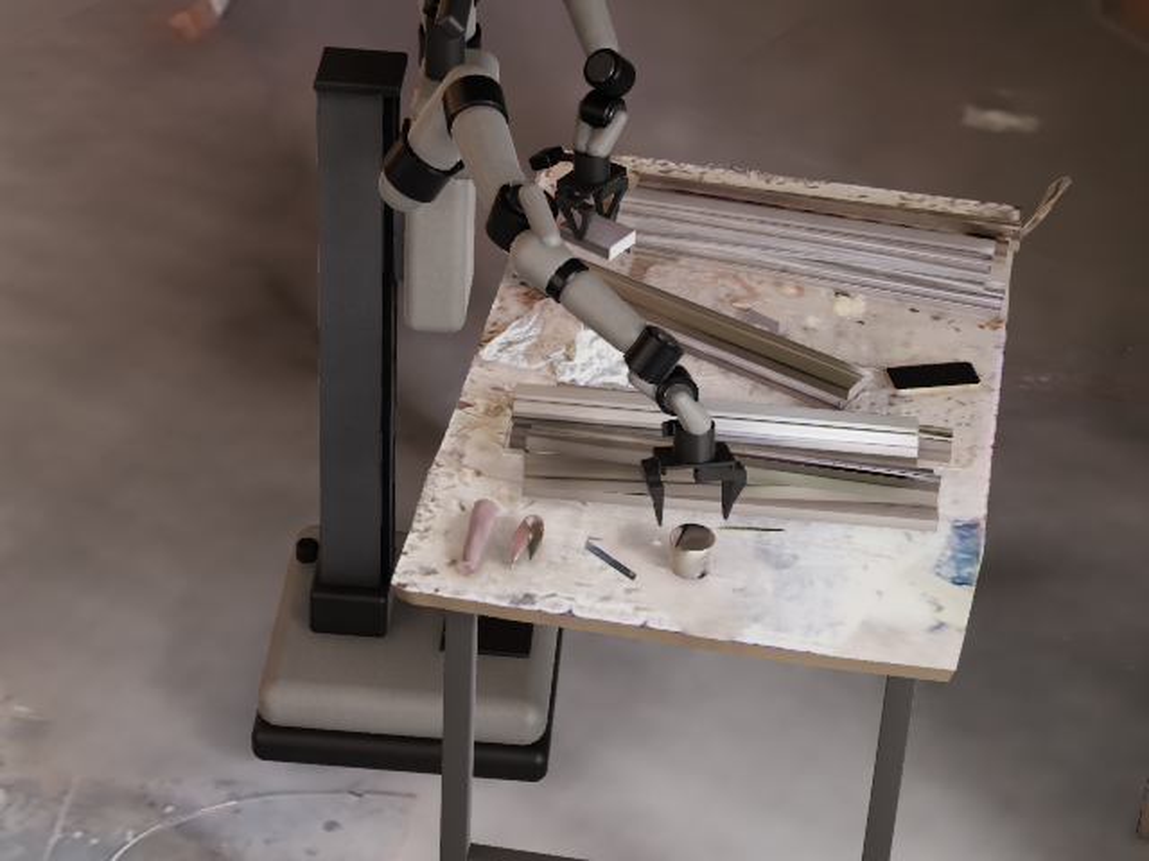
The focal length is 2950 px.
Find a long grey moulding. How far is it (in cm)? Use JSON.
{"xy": [891, 431], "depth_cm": 430.5}
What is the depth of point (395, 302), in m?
4.629
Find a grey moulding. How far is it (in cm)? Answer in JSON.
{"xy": [835, 230], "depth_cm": 471.2}
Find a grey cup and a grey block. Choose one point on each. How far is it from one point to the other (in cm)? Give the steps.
Grey cup: at (688, 540), depth ≈ 409.6 cm
Grey block: at (607, 237), depth ≈ 458.4 cm
Gap in the image plane ≈ 46.5 cm
Depth gap = 458.4 − 409.6 = 48.8 cm
Distance = √(gap in the image plane² + depth gap²) = √(46.5² + 48.8²) = 67.4 cm
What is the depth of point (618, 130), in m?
4.508
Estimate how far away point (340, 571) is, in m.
4.854
